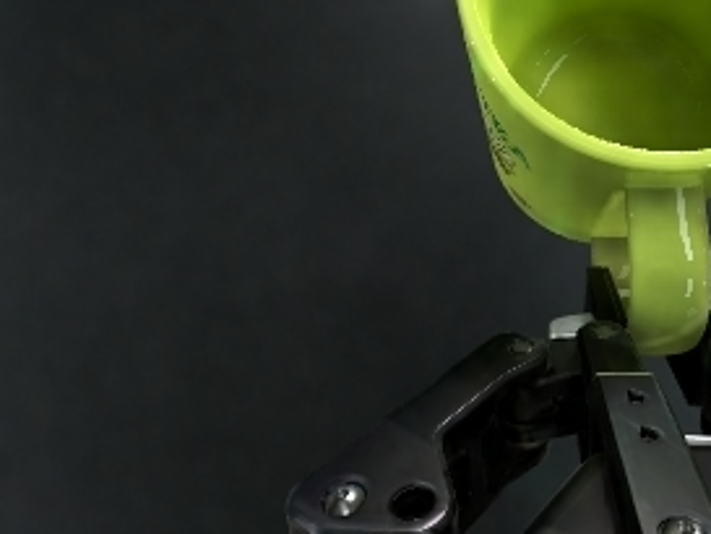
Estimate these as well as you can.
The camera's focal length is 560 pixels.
<question>The spot at pixel (154, 220) to the lime green mug at pixel (618, 66), how far? Roughly is fine. Write numbers in words.</question>
<answer>eleven inches</answer>
<question>Which would the camera see as farther away: the spot at pixel (306, 405) or the lime green mug at pixel (618, 66)?</question>
<answer>the spot at pixel (306, 405)</answer>
<question>Any idea how far the spot at pixel (306, 394) is from the spot at pixel (350, 76)? Roughly is fine. Write numbers in words.</question>
<answer>seven inches</answer>
<question>The spot at pixel (668, 76) is how far from the spot at pixel (477, 321)? Roughly is fine. Write numbers in words.</question>
<answer>seven inches</answer>
